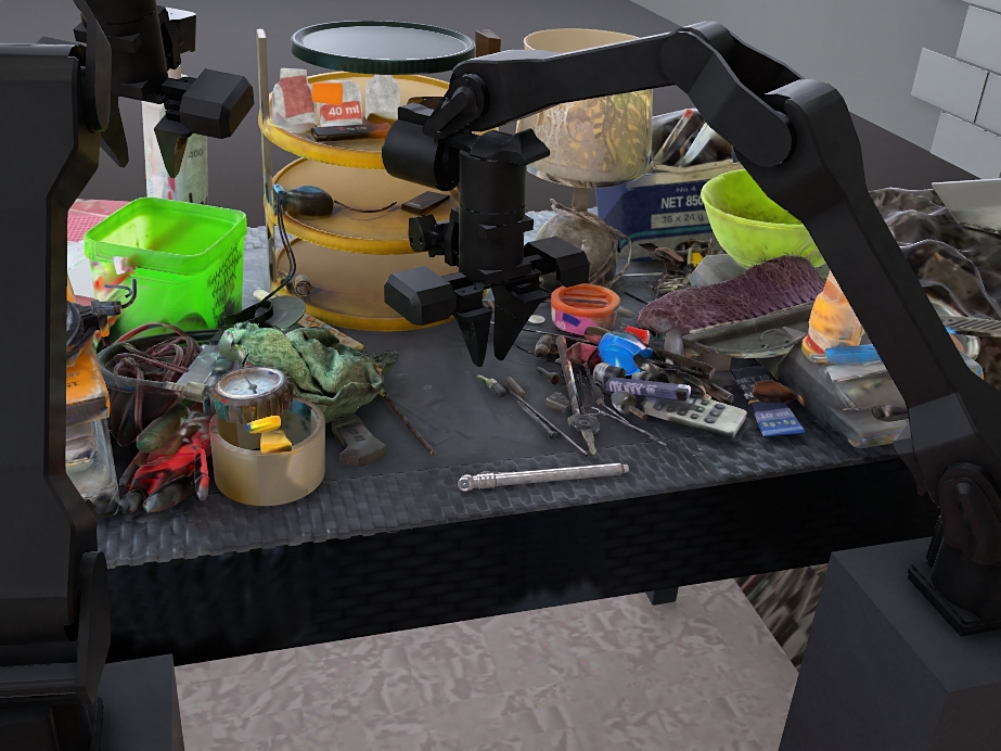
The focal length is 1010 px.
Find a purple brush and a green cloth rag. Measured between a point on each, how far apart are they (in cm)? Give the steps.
Purple brush: pixel (698, 313), depth ~ 97.5 cm
Green cloth rag: pixel (304, 361), depth ~ 82.9 cm
Offset in the image plane ~ 35.3 cm
Depth offset = 97.5 - 82.9 = 14.6 cm
Straight-line distance = sqrt(offset in the image plane**2 + depth offset**2) = sqrt(35.3**2 + 14.6**2) = 38.2 cm
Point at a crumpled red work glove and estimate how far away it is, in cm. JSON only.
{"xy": [165, 478], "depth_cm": 76.0}
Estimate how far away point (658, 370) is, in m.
0.94
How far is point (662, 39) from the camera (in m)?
0.70
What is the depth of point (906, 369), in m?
0.68
